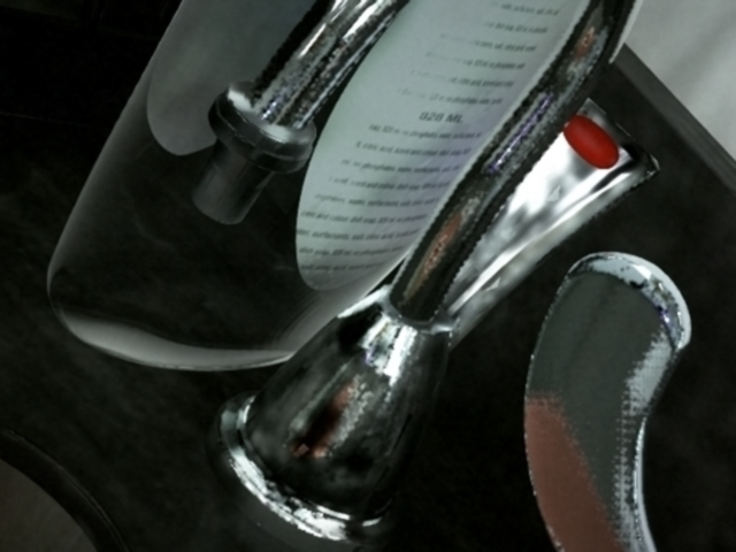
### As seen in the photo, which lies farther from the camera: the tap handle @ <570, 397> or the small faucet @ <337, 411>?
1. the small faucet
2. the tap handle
1. the small faucet

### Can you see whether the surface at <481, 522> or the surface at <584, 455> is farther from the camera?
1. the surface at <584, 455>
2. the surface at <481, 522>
2. the surface at <481, 522>

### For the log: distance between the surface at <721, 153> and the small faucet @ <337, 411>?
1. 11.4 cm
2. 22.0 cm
1. 11.4 cm

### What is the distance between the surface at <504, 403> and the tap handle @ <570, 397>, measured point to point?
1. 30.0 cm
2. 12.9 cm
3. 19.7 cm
2. 12.9 cm

